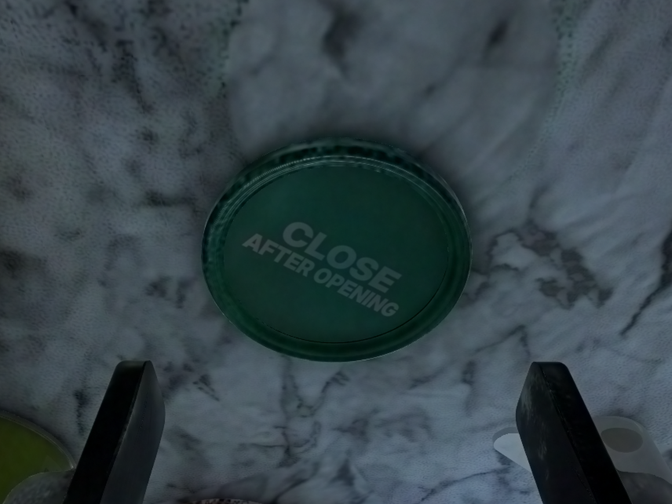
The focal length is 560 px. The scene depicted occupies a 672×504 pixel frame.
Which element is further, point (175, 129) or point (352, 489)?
point (352, 489)

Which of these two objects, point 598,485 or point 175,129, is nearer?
point 598,485

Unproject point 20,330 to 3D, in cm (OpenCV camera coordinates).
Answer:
(-11.7, 2.9, 20.6)

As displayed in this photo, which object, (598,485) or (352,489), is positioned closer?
(598,485)

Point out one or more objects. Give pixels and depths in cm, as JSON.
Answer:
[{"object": "green lid", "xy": [374, 248], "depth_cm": 18.2}]

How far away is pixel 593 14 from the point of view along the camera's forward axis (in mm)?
147

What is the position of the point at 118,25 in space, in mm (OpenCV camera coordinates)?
(-55, -58, 144)

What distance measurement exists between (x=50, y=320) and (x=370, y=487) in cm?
16.7

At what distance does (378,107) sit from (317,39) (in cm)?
2.5

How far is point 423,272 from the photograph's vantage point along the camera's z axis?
0.189 metres

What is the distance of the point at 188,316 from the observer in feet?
0.669

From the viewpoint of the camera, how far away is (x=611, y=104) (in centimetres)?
16.1

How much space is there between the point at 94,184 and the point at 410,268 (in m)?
0.103

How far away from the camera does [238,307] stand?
0.639 ft

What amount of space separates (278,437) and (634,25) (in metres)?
0.200

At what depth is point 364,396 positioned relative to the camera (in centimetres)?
23.3

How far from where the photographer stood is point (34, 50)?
14.7cm

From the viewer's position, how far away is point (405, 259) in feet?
0.608
